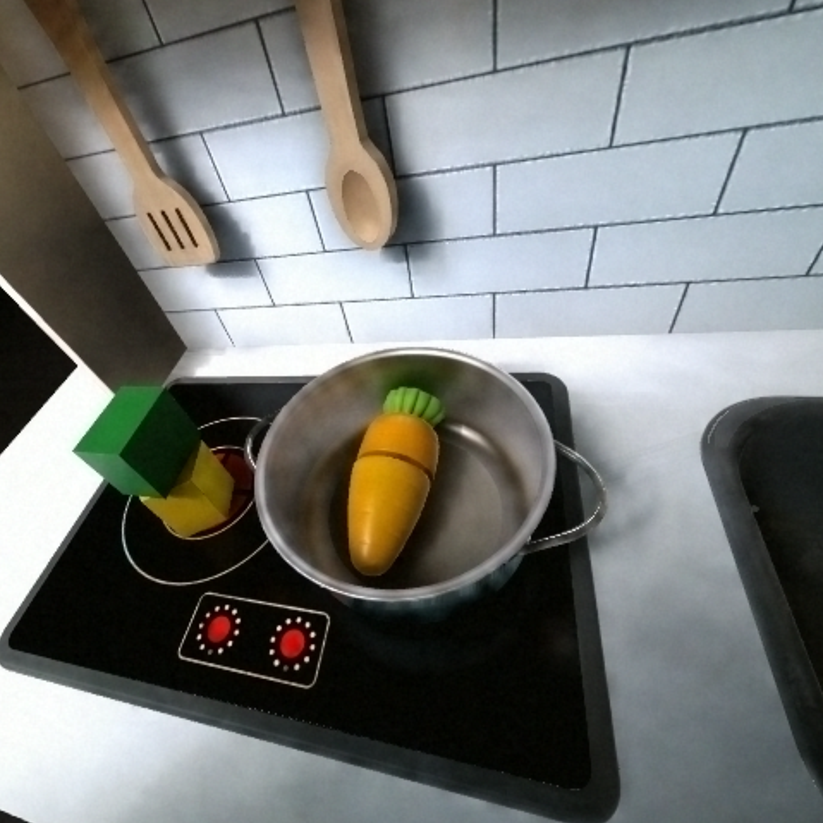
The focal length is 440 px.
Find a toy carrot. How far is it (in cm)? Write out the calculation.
Location: (382, 528)
Edge pixels: (389, 457), (389, 568)
Size in pixels = 568 - 457 = 111 px
Actual size ≈ 4.6 cm
Depth = focal length · actual size / size in pixels = 440 · 4.6 / 111 = 18.2 cm
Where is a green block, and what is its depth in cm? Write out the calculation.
Location: (150, 438)
Edge pixels: (111, 484), (176, 400)
Size in pixels = √((176 - 111)² + (484 - 400)²) = 106 px
Actual size ≈ 4.8 cm
Depth = focal length · actual size / size in pixels = 440 · 4.8 / 106 = 19.9 cm
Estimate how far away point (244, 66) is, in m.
0.20
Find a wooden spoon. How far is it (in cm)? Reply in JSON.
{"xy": [353, 172], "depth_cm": 20.7}
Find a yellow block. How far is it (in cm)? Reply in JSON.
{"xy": [188, 502], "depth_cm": 21.9}
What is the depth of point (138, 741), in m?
0.18
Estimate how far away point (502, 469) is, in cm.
21.8
